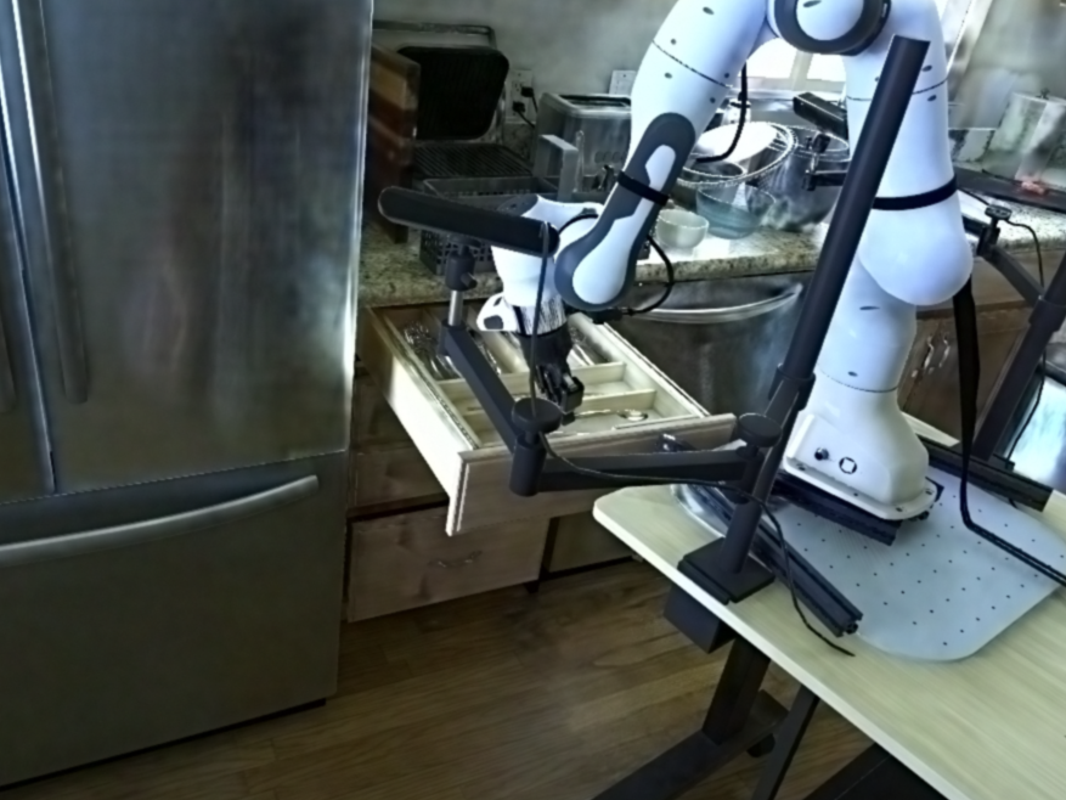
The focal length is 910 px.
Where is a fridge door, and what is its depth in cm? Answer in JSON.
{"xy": [135, 85], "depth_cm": 109.3}
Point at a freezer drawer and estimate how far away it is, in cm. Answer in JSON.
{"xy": [37, 604], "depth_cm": 141.7}
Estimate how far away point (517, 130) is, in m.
2.21
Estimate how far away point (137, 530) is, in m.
1.36
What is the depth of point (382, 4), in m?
1.94
